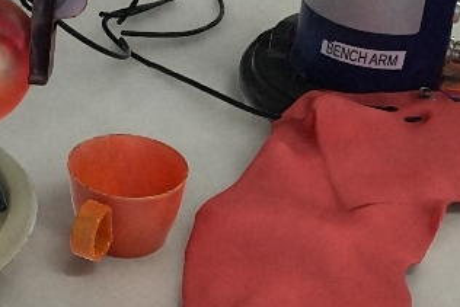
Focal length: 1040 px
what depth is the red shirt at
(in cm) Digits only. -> 49
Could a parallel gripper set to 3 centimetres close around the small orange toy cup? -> no
